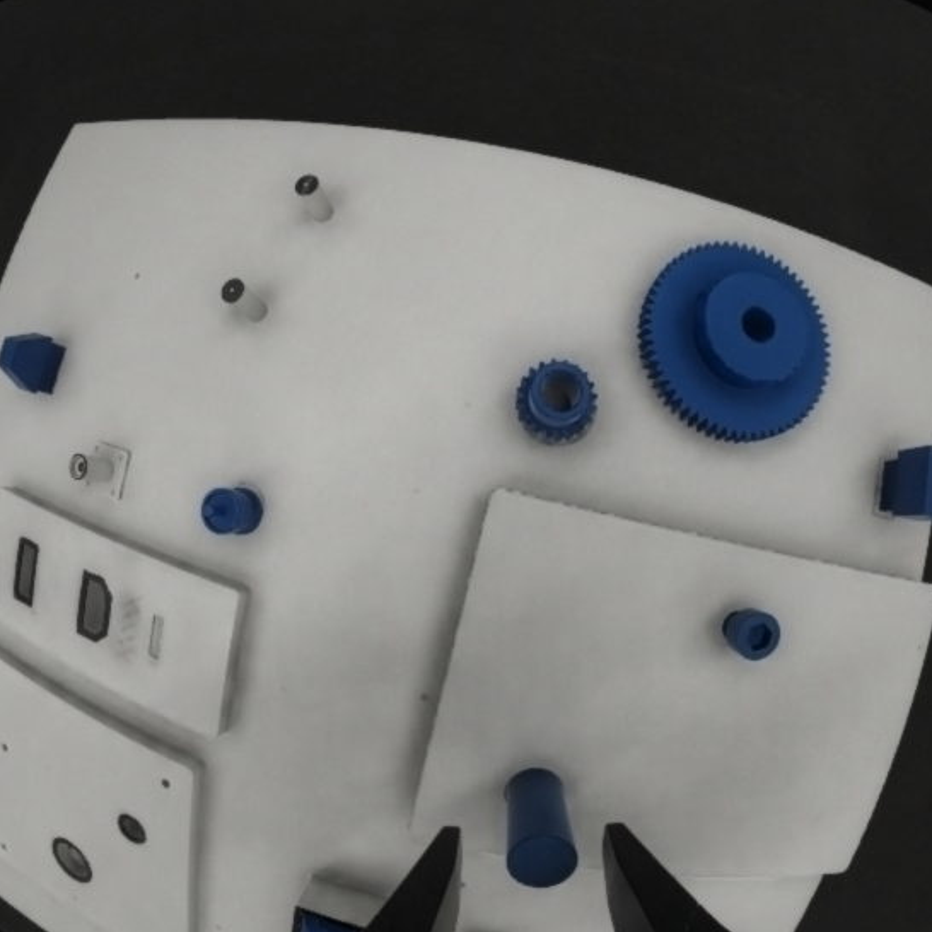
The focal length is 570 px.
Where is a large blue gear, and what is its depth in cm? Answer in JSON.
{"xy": [757, 357], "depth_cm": 14.5}
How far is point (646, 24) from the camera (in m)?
0.19
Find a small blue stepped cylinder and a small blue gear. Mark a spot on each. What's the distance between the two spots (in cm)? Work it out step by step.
Small blue stepped cylinder: pixel (231, 518), depth ~ 14.7 cm
Small blue gear: pixel (569, 372), depth ~ 14.4 cm
Offset across the image ~ 10.2 cm
Depth offset = 14.7 - 14.4 = 0.3 cm
Distance = sqrt(offset across the image**2 + depth offset**2) = sqrt(10.2**2 + 0.3**2) = 10.2 cm
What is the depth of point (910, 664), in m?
0.14
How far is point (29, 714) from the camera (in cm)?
14.1
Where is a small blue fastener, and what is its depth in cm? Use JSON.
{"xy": [751, 625], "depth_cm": 12.8}
